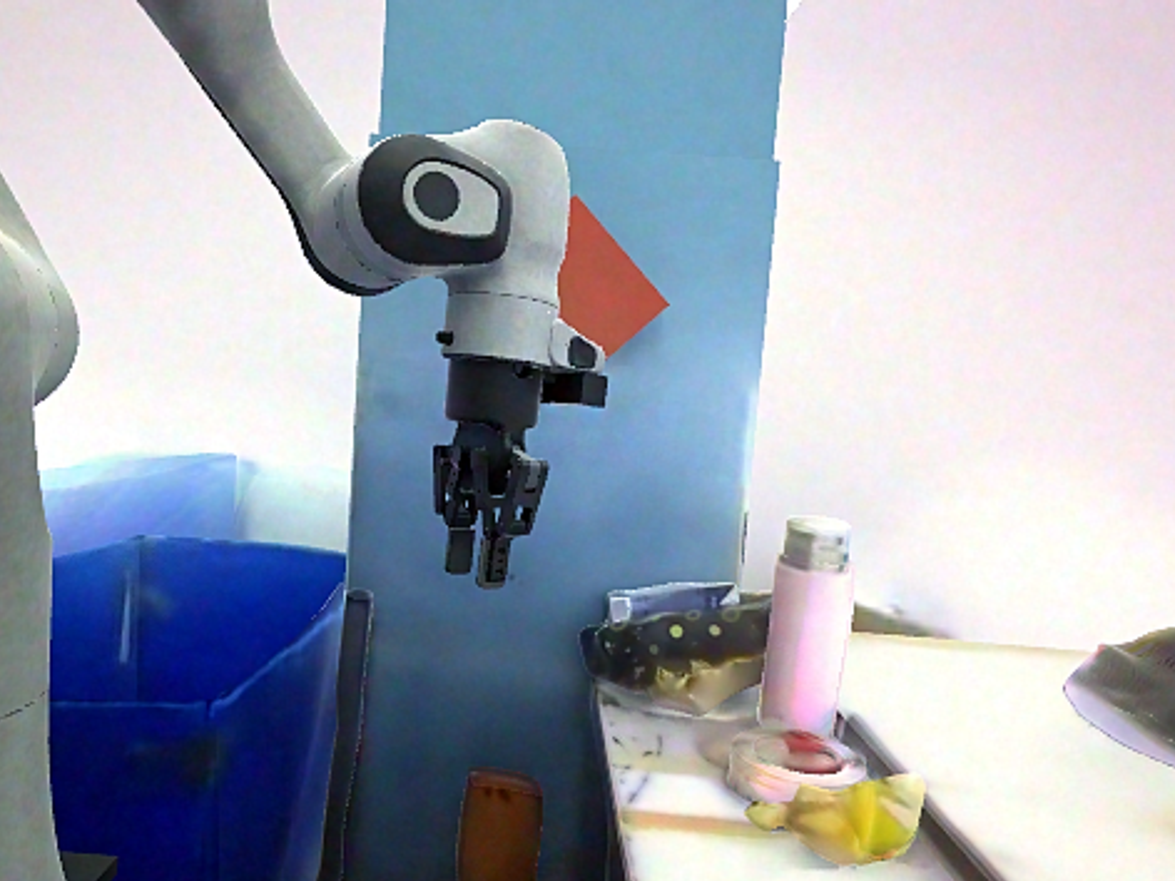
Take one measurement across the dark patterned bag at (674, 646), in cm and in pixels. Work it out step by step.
Physical size ≈ 13.4 cm
Endpoints: (674, 582), (674, 711)
Size in the image = 711 - 582 = 129 px
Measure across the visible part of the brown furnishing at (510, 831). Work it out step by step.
Physical size ≈ 7.3 cm
Endpoints: (458, 831), (542, 831)
Size in the image = 542 - 458 = 84 px
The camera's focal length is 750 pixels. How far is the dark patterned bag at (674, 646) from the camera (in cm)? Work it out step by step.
Distance from the camera = focal length * physical size / size in the image = 750 * 13.4 / 129 = 77.9 cm
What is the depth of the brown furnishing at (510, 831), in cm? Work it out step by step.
Distance from the camera = focal length * physical size / size in the image = 750 * 7.3 / 84 = 65.2 cm
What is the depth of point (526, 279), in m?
0.554
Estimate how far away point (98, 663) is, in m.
1.221
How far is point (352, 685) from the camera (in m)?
0.783
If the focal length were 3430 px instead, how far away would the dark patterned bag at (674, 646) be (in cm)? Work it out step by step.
Distance from the camera = focal length * physical size / size in the image = 3430 * 13.4 / 129 = 356.3 cm
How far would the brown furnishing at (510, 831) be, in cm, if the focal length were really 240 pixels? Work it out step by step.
Distance from the camera = focal length * physical size / size in the image = 240 * 7.3 / 84 = 20.9 cm
